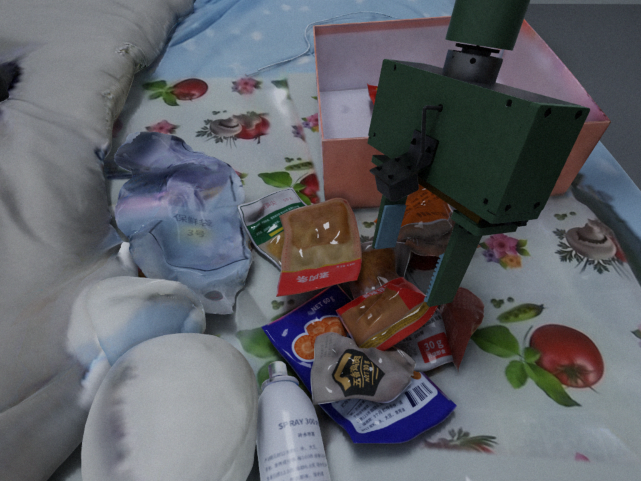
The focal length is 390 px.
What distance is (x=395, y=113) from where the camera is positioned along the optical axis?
12.13 inches

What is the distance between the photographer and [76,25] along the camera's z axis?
2.179 feet

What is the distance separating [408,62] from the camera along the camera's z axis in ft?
1.025

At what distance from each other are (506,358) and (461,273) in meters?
0.141

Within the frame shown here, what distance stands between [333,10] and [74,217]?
756 millimetres

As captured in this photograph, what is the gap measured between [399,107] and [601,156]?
423 millimetres

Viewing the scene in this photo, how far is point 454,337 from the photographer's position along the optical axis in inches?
14.31

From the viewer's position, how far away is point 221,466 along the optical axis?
0.253 meters

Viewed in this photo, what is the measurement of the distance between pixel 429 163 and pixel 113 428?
0.907ft

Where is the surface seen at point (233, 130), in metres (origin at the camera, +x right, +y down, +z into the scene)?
(-0.139, -0.174, 0.617)

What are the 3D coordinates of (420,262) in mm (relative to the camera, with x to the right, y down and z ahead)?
(117, 25, 457)

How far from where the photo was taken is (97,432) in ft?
0.846

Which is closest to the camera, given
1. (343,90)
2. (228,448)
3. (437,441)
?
(228,448)

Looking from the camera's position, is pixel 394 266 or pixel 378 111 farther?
pixel 394 266

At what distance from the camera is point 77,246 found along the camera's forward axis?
0.404 meters

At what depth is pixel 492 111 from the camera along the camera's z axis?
226 mm

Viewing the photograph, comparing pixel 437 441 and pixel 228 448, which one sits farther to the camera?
pixel 437 441
